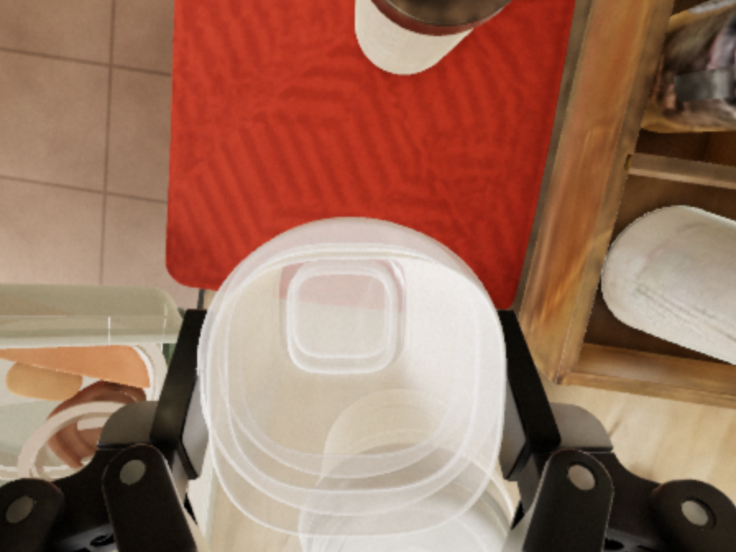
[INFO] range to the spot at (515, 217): 242 mm
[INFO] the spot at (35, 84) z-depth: 1027 mm
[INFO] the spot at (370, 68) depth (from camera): 220 mm
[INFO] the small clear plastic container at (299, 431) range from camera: 137 mm
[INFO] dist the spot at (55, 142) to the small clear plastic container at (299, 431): 1246 mm
